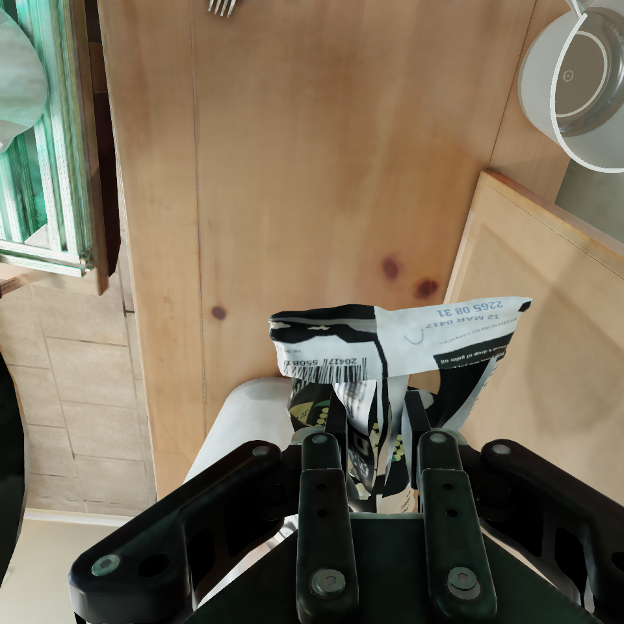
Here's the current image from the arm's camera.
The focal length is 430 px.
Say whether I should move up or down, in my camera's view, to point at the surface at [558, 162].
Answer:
up
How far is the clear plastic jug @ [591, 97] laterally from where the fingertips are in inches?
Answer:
right by 8.9 in
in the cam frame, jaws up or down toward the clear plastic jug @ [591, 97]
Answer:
up
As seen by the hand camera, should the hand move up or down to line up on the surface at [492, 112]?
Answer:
up
